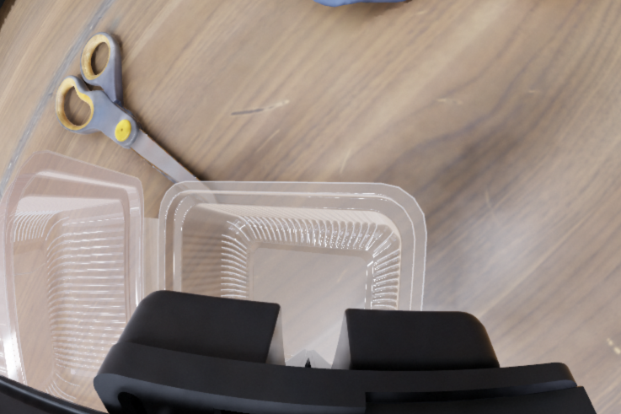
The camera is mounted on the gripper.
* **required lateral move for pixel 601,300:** right
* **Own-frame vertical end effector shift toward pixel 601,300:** up
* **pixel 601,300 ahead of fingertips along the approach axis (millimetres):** 13
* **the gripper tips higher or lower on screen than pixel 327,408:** higher
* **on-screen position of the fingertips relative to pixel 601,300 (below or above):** below
